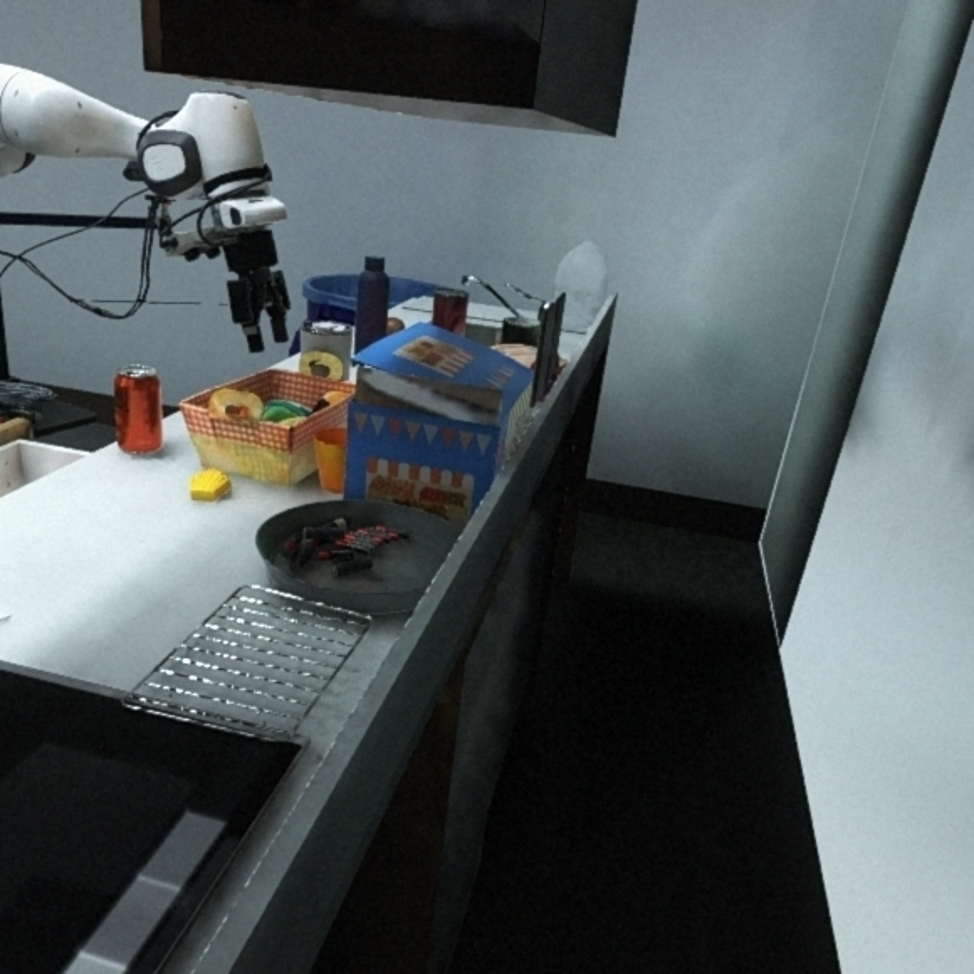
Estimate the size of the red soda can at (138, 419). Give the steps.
Real span: about 13.2 cm
Opposite edges: (138, 366), (138, 455)
Apparent span = 455 - 366 = 89 px
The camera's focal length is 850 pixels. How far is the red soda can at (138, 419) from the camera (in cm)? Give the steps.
Depth = focal length * real span / apparent span = 850 * 13.2 / 89 = 126.1 cm
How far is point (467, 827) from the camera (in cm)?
125.3
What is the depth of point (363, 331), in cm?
188.5
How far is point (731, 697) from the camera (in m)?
2.36
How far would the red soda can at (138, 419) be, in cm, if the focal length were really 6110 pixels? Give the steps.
Depth = focal length * real span / apparent span = 6110 * 13.2 / 89 = 906.2 cm
